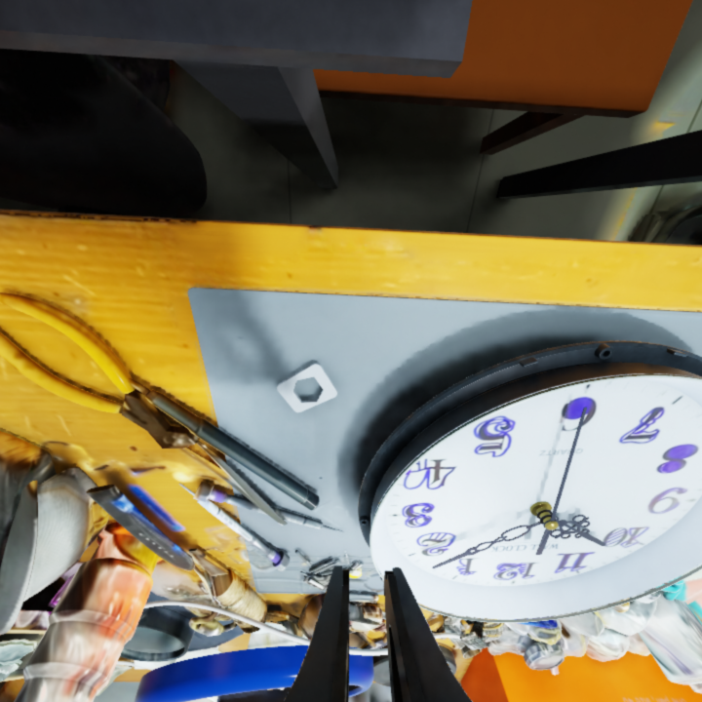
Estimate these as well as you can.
* **camera-to-white wall clock at (468, 504) distance:** 0.149 metres
* **Euclidean pixel (145, 195)–the yellow handled cutters at (147, 420):** 0.544 metres
* **estimated depth of the yellow handled cutters at (147, 420):** 0.166 metres
* **camera-nearest of pixel (569, 682) and pixel (419, 175):** pixel (569, 682)
* **which nearer pixel (258, 76) or pixel (566, 619):** pixel (258, 76)
* **pixel (637, 172) depth (from camera):** 0.447 metres
* **pixel (58, 561) depth:** 0.179 metres
